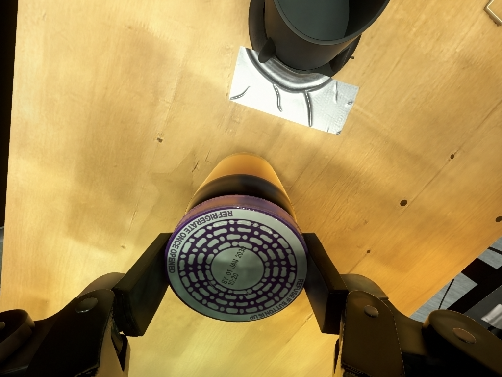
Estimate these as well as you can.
**Question:** Gripper-frame vertical error to the black cup located at 296,81?
**Answer:** up by 4.0 in

**Question:** Lateral offset direction of the black cup located at 296,81 relative to the TCP: left or right?
**Answer:** right

**Question:** How far forward until the jaws are level with the black cup located at 296,81?
**Answer:** ~4.5 in

